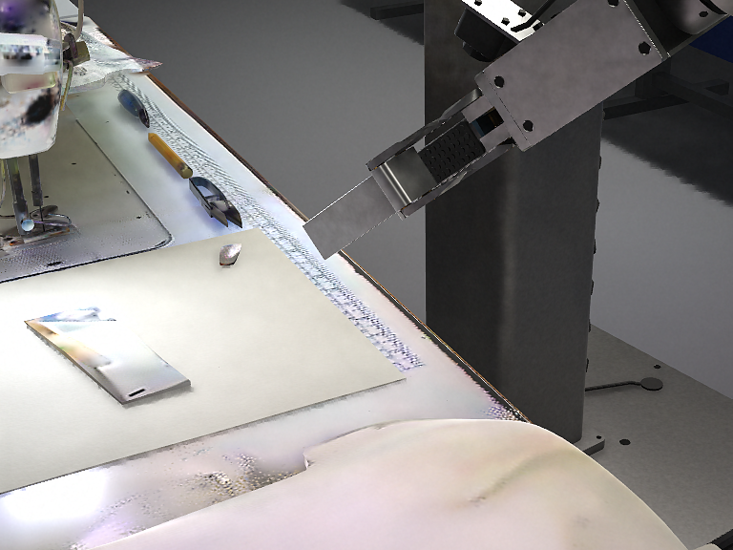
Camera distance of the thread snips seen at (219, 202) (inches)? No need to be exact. 40 inches
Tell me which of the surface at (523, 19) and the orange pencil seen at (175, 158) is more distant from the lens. The orange pencil seen at (175, 158)
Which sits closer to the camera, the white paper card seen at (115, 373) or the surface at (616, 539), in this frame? The surface at (616, 539)
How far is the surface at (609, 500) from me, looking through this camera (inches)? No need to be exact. 24 inches
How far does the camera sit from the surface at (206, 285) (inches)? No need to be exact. 35 inches
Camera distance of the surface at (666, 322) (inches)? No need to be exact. 92 inches
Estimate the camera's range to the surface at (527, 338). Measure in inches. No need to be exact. 52 inches
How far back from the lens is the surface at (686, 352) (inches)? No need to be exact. 88 inches
